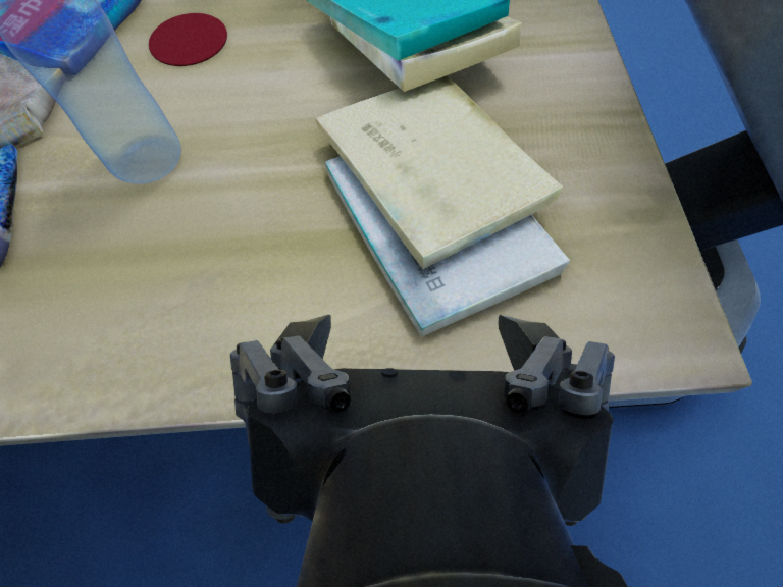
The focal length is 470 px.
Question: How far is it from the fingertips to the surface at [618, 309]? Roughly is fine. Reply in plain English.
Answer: The gap between the jaw tips and the surface at [618, 309] is about 25 centimetres.

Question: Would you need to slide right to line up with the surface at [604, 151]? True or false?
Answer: True.

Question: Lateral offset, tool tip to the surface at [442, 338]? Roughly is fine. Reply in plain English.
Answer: The sideways correction needed to align the end effector with the surface at [442, 338] is 3 centimetres right.

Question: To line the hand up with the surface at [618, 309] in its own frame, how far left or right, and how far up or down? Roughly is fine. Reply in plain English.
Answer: The in-plane displacement from the gripper axis to the surface at [618, 309] amounts to 18 centimetres right and 4 centimetres down.

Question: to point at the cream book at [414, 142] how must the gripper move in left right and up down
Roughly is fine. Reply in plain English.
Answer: For a straight-on approach to the cream book at [414, 142], shift the end effector 1 centimetre right and 10 centimetres up.

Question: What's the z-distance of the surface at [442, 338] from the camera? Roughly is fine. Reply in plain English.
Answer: The surface at [442, 338] lies at roughly 39 centimetres from the camera.

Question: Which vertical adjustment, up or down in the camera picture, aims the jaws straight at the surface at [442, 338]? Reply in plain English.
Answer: In the wrist camera frame, the gripper points at the surface at [442, 338] by going down.

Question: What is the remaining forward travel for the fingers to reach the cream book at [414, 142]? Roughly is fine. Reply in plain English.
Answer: The remaining forward travel before the fingers are even with the cream book at [414, 142] is 24 centimetres.

